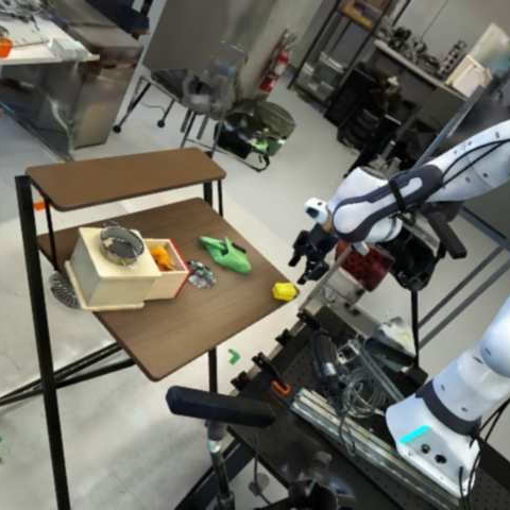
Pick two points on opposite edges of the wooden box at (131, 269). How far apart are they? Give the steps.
Actual size ≈ 27.9 cm
Edges: (65, 269), (188, 269)
Size in the image = 188 − 65 = 123 px
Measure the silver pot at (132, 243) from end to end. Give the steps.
Actual size ≈ 9.4 cm
Edges: (100, 236), (141, 254)
Size in the image = √((141 − 100)² + (254 − 236)²) = 45 px
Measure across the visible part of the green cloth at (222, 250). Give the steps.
Actual size ≈ 16.3 cm
Edges: (202, 237), (250, 269)
Size in the image = √((250 − 202)² + (269 − 237)²) = 58 px
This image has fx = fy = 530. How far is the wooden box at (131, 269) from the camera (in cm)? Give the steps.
Depth = focal length × actual size / size in the image = 530 × 27.9 / 123 = 120.2 cm
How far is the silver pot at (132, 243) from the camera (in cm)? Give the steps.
Depth = focal length × actual size / size in the image = 530 × 9.4 / 45 = 110.7 cm
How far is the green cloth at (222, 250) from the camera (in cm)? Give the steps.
Depth = focal length × actual size / size in the image = 530 × 16.3 / 58 = 148.9 cm
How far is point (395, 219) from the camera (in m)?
1.21
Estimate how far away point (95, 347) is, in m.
1.99
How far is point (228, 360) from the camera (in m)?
2.26
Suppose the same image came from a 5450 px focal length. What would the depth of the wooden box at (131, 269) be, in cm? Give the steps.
Depth = focal length × actual size / size in the image = 5450 × 27.9 / 123 = 1236.2 cm
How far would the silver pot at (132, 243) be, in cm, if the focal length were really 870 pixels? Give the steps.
Depth = focal length × actual size / size in the image = 870 × 9.4 / 45 = 181.7 cm
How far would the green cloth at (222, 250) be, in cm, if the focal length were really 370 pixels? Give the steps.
Depth = focal length × actual size / size in the image = 370 × 16.3 / 58 = 104.0 cm
